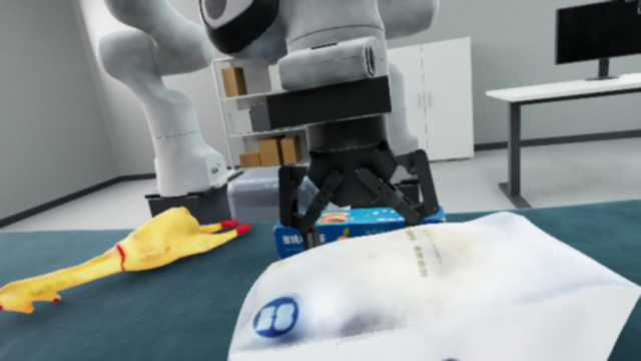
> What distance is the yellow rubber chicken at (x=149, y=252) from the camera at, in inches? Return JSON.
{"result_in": 19.4}
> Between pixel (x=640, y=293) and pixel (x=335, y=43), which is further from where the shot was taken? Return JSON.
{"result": "pixel (x=335, y=43)"}
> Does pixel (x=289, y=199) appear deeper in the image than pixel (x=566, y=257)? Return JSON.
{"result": true}
